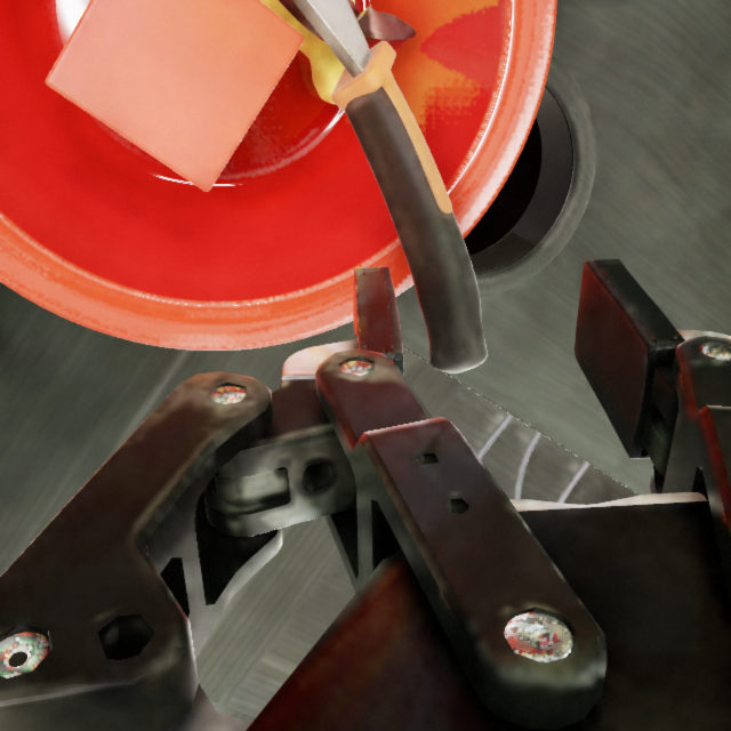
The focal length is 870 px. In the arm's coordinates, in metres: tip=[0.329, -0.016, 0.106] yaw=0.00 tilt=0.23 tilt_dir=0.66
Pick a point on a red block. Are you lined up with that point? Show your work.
Red block: at (157, 94)
Where the gripper would land: (377, 218)
Gap right in the image ≈ -0.059 m
Gap up in the image ≈ 0.038 m
Image right, in the arm's axes = (cos(yaw), sin(yaw)) = (cos(0.00), sin(0.00)) = (1.000, 0.000)
Image up, in the arm's axes = (-sin(yaw), cos(yaw)) = (0.000, 1.000)
Move = gap right × image right + gap up × image up = -0.059 × (1.000, 0.000) + 0.038 × (0.000, 1.000) = (-0.059, 0.038) m
Target = tip + move = (0.329, -0.016) + (-0.059, 0.038) = (0.270, 0.022) m
Length of the move = √((-0.059)² + 0.038²) = 0.070 m
Lined up (within 0.02 m)? 0.070 ≥ 0.02, so no
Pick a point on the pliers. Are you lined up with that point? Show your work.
Pliers: at (439, 260)
Where the gripper would land: (377, 218)
Gap right in the image ≈ 0.008 m
Gap up in the image ≈ -0.005 m
Image right, in the arm's axes = (cos(yaw), sin(yaw)) = (cos(0.00), sin(0.00)) = (1.000, 0.000)
Image up, in the arm's axes = (-sin(yaw), cos(yaw)) = (0.000, 1.000)
Move = gap right × image right + gap up × image up = 0.008 × (1.000, 0.000) + (-0.005) × (0.000, 1.000) = (0.008, -0.005) m
Target = tip + move = (0.329, -0.016) + (0.008, -0.005) = (0.337, -0.021) m
Length of the move = √(0.008² + (-0.005)²) = 0.009 m
Lined up (within 0.02 m)? 0.009 < 0.02, so yes
